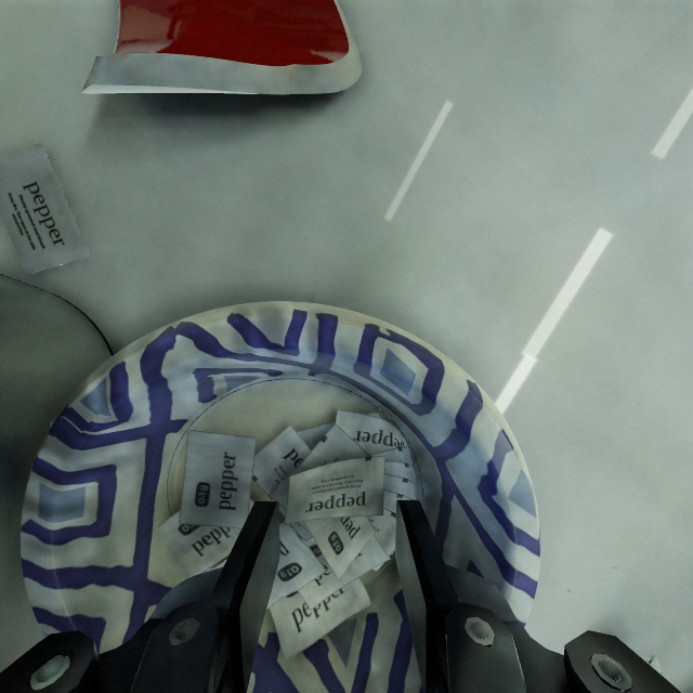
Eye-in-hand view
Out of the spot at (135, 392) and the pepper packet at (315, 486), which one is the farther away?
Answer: pepper packet at (315, 486)
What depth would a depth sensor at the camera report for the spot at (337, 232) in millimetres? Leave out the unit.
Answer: 109
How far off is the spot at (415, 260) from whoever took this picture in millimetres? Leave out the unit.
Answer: 111
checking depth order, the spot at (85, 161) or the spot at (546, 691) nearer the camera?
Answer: spot at (546, 691)
